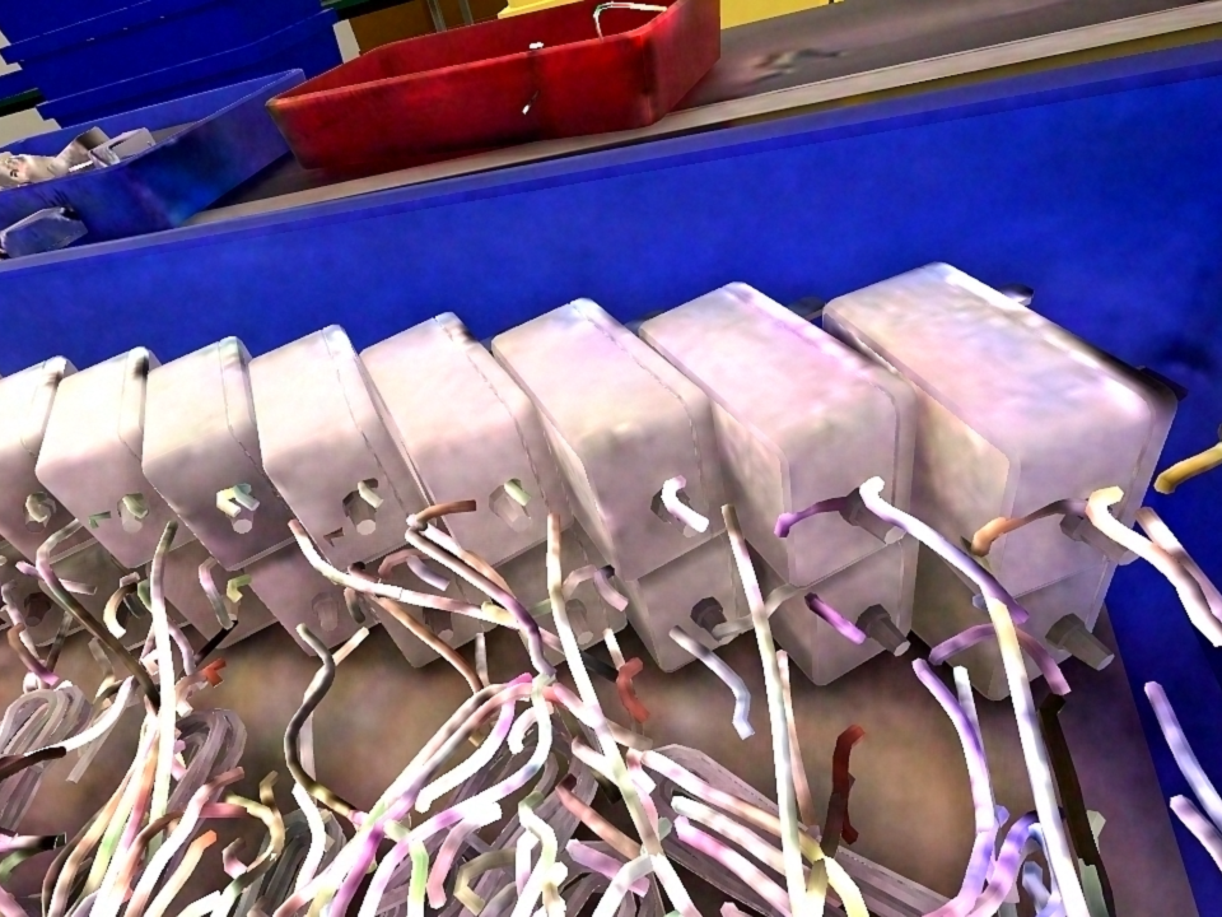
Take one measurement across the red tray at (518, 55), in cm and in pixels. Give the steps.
Real span ≈ 39.1 cm
Edges: (265, 107), (720, 51)
Span in pixels = √((720 - 265)² + (107 - 51)²) = 458 px
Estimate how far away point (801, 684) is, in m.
0.16
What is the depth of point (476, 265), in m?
0.18
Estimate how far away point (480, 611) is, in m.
0.15
